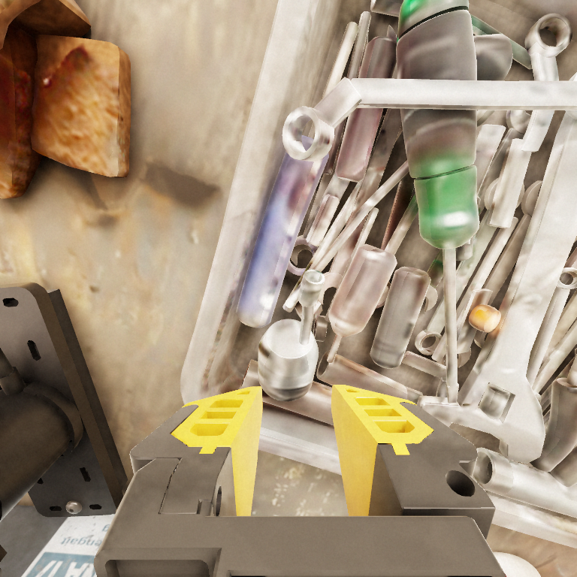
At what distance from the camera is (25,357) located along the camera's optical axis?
0.654ft

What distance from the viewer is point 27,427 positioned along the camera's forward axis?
18.2 cm

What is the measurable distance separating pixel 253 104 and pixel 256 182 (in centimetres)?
3.3

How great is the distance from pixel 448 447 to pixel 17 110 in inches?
9.48

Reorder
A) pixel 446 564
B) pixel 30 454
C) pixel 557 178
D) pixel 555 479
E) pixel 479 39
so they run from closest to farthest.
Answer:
pixel 446 564
pixel 479 39
pixel 557 178
pixel 30 454
pixel 555 479

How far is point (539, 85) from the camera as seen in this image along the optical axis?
4.49 inches

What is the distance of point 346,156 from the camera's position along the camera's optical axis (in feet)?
0.491

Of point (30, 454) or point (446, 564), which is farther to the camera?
point (30, 454)

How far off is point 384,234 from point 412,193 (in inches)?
1.10

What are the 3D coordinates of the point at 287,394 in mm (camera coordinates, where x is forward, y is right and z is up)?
(173, -1, -62)

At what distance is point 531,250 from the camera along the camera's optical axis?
0.533 feet

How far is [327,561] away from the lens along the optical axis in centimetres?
4.9

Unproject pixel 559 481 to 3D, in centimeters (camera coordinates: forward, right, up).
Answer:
(20.0, 18.4, -13.2)

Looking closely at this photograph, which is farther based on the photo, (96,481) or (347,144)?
(96,481)

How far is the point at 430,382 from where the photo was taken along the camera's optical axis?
0.702ft

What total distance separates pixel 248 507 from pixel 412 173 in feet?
0.517

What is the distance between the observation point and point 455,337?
174 mm
